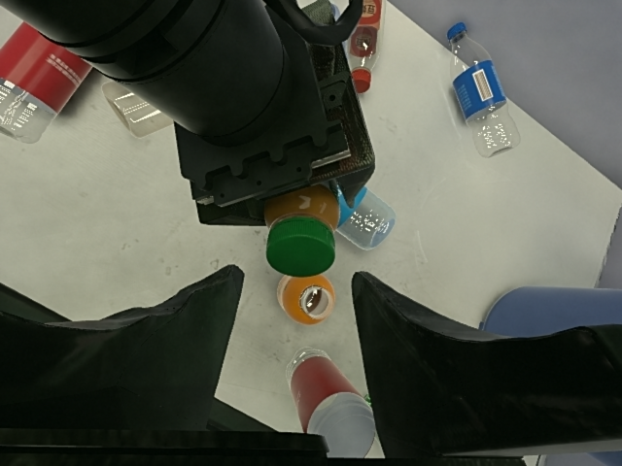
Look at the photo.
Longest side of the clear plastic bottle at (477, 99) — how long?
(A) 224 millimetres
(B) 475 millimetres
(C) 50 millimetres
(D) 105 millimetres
(A) 224 millimetres
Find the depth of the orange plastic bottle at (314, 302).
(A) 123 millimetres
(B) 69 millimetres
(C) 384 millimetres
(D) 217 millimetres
(C) 384 millimetres
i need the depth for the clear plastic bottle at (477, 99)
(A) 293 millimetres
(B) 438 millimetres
(B) 438 millimetres
